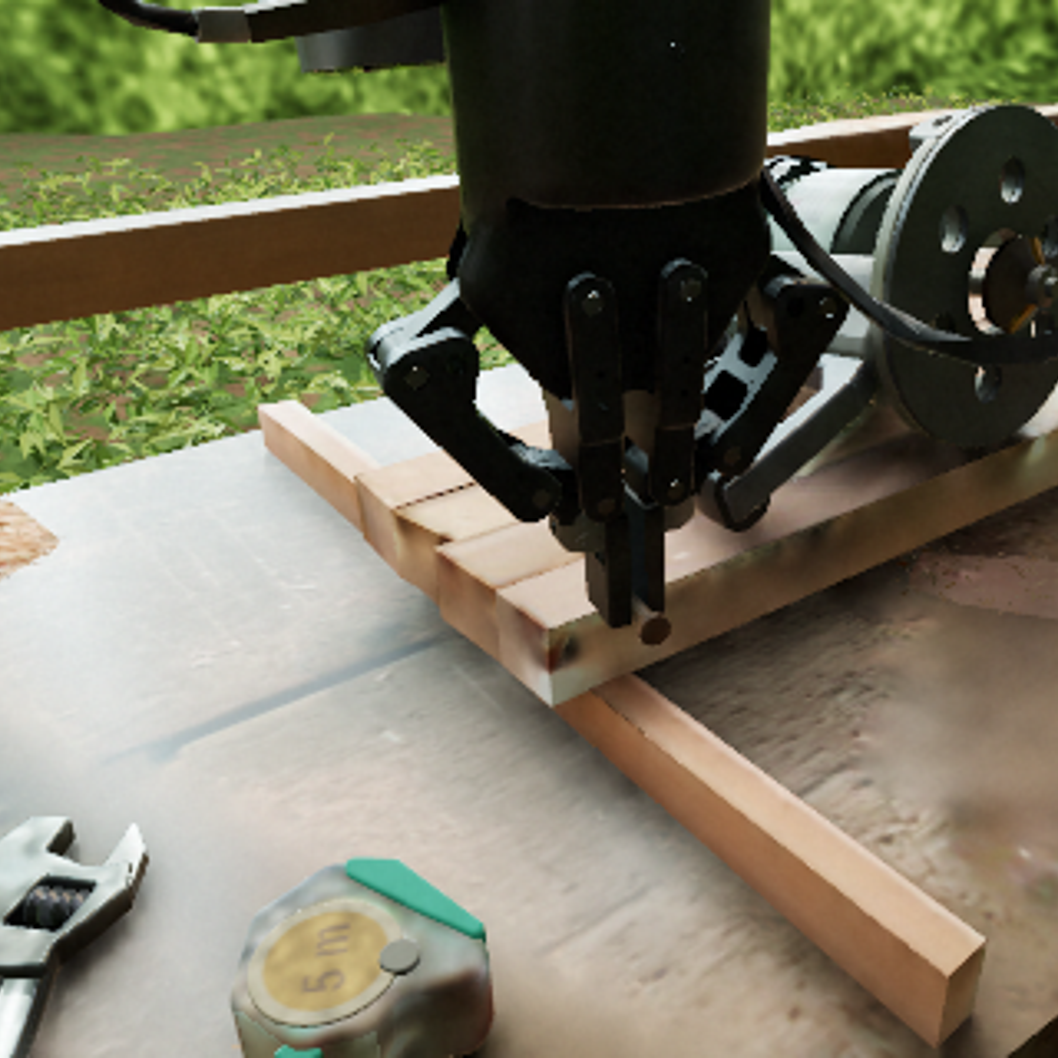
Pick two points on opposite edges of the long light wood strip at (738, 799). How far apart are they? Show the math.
Actual size ~ 17.3 cm
Edge pixels: (602, 681), (975, 1007)
Size in pixels = sqrt((975 - 602)**2 + (1007 - 681)**2) = 495 px
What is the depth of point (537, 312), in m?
0.256
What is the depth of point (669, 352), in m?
0.268
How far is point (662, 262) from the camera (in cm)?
26.3
